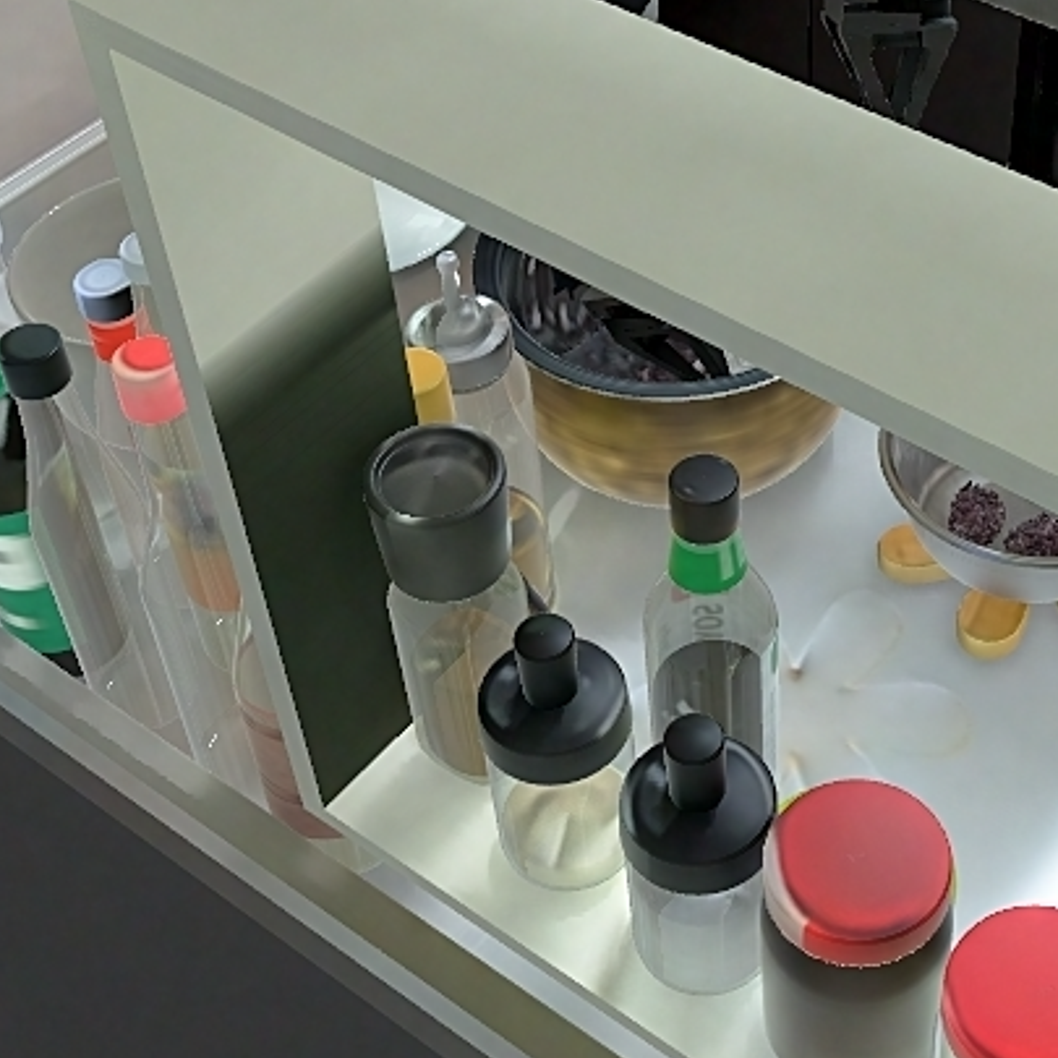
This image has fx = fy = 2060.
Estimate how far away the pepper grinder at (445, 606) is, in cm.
85.1
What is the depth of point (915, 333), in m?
0.528
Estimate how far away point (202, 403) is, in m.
0.754
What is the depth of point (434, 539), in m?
0.808
